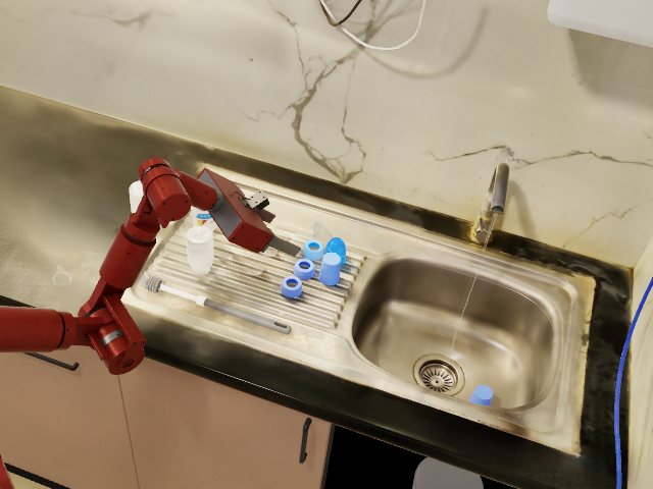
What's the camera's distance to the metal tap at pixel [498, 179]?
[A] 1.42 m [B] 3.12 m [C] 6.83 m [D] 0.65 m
A

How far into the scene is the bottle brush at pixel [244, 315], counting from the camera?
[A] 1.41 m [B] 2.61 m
A

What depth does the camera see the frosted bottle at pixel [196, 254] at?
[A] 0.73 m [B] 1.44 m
B

